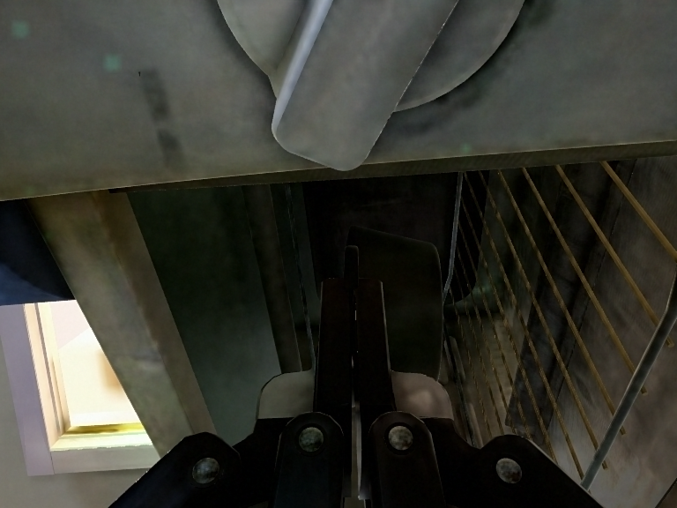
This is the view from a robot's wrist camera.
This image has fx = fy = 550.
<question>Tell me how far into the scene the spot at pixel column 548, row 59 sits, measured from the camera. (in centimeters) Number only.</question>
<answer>7.4</answer>
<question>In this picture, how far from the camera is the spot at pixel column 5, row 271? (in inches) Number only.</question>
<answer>3.7</answer>
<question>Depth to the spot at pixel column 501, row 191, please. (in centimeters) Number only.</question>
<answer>35.8</answer>
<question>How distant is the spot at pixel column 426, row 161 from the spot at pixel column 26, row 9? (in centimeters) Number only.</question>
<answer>6.5</answer>
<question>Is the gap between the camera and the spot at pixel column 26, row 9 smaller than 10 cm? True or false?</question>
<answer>True.</answer>
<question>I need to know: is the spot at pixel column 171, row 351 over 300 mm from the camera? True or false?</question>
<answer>False.</answer>
